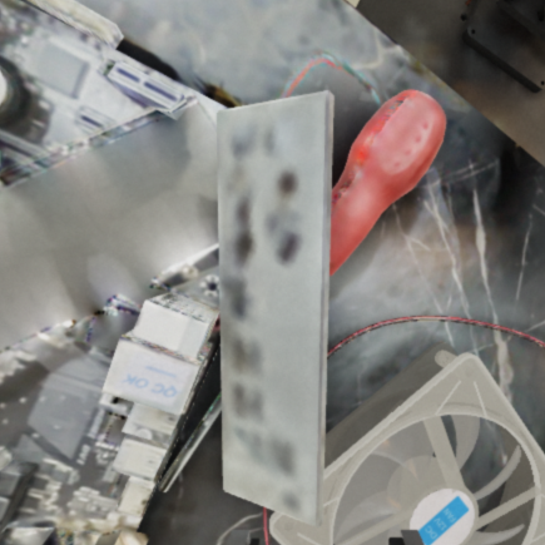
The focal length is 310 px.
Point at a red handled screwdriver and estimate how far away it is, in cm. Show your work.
Position in the image: (414, 138)
Edges: (347, 159), (396, 199)
Apparent span = √((396 − 347)² + (199 − 159)²) = 63 px
True span ≈ 2.7 cm
Depth = focal length × true span / apparent span = 310 × 2.7 / 63 = 13.3 cm
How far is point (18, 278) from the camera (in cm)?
12.1
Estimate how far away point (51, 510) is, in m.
0.134
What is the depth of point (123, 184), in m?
0.123
